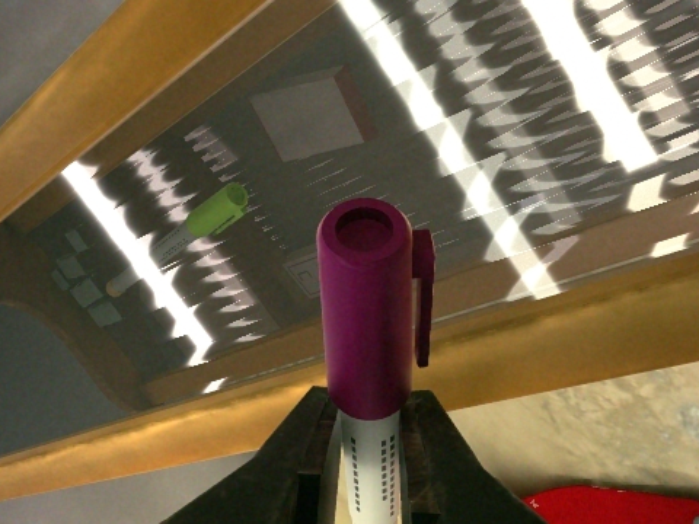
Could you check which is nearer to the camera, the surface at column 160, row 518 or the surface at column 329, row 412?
surface at column 329, row 412
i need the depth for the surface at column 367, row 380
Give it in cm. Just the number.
12.3
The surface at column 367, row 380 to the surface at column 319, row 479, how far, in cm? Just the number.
2.2
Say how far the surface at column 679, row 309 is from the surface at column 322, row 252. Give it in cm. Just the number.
6.2
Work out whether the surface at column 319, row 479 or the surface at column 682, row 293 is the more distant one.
surface at column 682, row 293
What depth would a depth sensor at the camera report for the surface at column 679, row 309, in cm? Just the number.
13.4
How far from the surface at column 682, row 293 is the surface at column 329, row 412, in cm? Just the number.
5.6
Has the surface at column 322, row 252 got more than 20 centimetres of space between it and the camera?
Nope.
